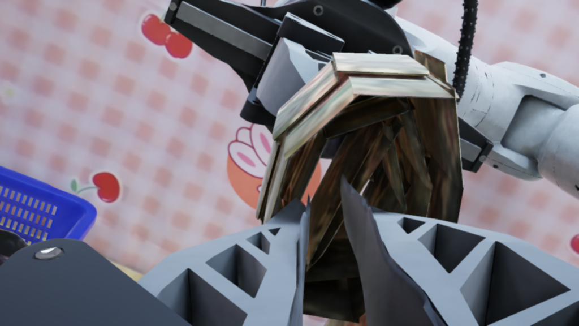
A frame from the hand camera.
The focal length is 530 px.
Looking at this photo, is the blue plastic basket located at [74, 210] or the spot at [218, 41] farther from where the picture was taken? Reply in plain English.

The blue plastic basket located at [74, 210] is more distant.

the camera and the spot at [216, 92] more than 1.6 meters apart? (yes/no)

No.

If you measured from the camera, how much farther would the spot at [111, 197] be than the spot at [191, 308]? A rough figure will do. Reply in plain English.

The spot at [111, 197] is 0.64 meters farther back.

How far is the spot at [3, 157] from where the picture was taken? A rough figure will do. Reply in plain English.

Estimated at 0.70 meters.

